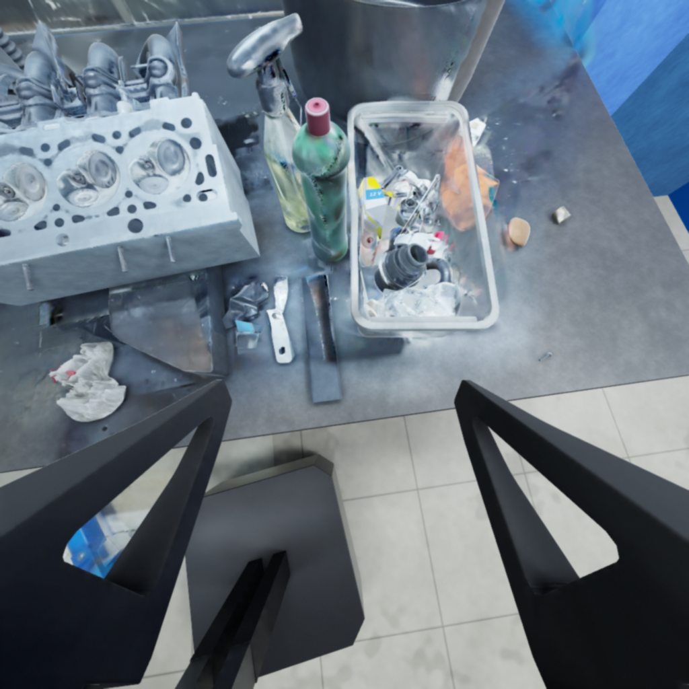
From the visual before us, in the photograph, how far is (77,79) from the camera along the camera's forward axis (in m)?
0.37

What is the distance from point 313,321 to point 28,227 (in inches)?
14.15

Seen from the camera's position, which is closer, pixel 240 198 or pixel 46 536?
pixel 46 536

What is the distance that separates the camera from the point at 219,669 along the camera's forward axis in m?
0.57

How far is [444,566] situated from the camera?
1.09 metres

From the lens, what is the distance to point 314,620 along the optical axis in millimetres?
853

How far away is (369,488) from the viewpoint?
3.835ft

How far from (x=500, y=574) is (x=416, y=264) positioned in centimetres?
150.8

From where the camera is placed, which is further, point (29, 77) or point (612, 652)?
point (29, 77)

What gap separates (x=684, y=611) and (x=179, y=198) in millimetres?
417

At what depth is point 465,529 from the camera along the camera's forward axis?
1128mm

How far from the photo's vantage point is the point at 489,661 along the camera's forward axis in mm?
1015

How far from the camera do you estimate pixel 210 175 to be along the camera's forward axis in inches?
11.74

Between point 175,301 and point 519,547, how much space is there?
47.1 centimetres

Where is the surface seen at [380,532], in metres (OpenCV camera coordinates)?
(0.171, 0.892, 1.125)

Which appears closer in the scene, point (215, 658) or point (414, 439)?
point (215, 658)

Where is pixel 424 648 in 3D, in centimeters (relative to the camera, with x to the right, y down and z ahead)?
(34.4, 131.2, 102.5)
